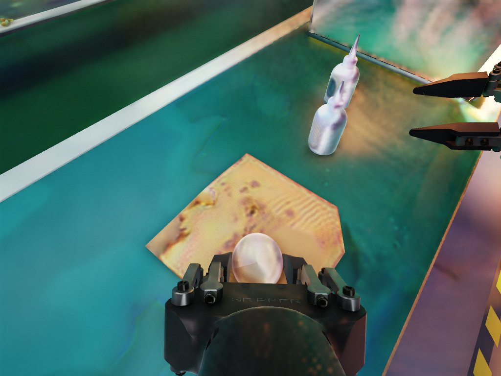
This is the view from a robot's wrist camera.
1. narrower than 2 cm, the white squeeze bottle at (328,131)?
no
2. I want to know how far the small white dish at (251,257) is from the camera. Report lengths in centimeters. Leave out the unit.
22
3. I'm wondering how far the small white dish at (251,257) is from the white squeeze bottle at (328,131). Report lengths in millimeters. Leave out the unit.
172
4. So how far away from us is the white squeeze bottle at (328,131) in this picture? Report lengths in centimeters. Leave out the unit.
29
